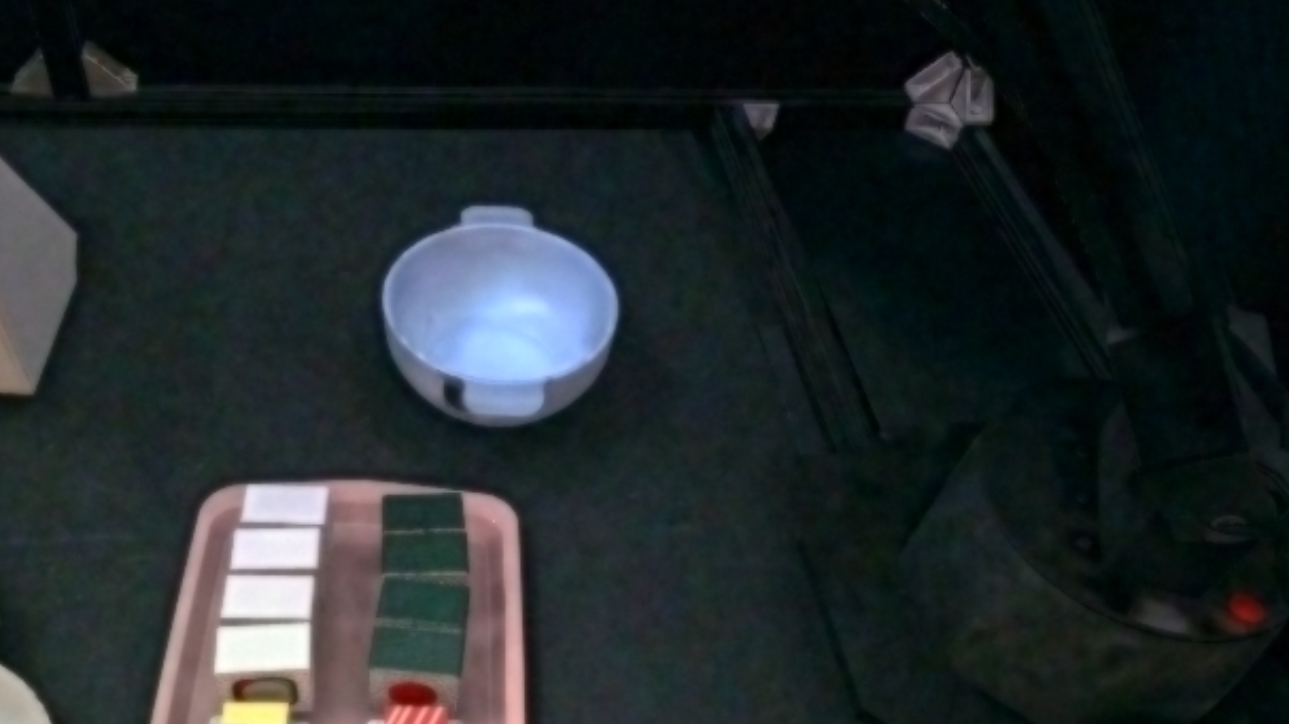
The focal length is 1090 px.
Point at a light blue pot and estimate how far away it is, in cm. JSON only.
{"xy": [466, 311], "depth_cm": 60.8}
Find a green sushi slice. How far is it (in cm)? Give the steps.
Location: (402, 555)
Endpoints: (382, 558), (469, 558)
Size in pixels = 469 − 382 = 87 px
True size ≈ 3.7 cm
Depth = focal length × true size ÷ size in pixels = 1090 × 3.7 ÷ 87 = 46.4 cm
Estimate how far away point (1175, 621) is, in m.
0.377
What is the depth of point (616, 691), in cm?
47.5
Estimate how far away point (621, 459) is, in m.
0.560
